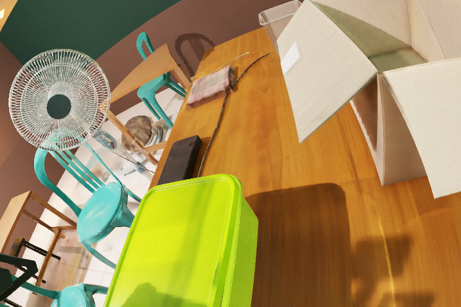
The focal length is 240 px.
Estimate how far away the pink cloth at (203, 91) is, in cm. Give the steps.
True span ≈ 15.7 cm
Edge pixels: (187, 99), (234, 77)
Apparent span = √((234 − 187)² + (99 − 77)²) = 52 px
Depth = focal length × true span / apparent span = 240 × 15.7 / 52 = 72.5 cm
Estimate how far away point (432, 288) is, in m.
0.16
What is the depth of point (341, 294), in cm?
23.1
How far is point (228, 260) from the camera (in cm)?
24.0
